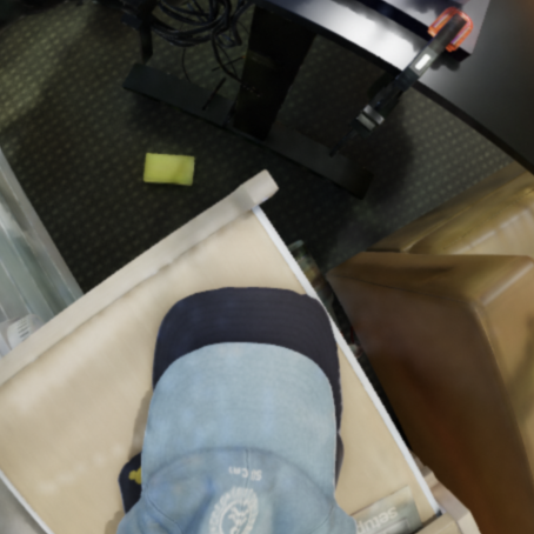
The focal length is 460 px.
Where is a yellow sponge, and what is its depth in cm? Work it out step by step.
Position in the image: (169, 171)
Edge pixels: (144, 167), (193, 171)
Size in pixels = √((193 - 144)² + (171 - 167)²) = 49 px
Real size ≈ 11.5 cm
Distance from the camera = focal length · real size / size in pixels = 460 · 11.5 / 49 = 108.0 cm
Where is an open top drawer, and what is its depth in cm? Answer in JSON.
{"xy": [79, 373], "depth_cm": 39.1}
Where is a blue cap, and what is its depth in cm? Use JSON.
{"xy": [251, 448], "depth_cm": 33.1}
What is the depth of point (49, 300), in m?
0.710
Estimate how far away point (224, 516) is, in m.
0.297
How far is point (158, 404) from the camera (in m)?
0.351
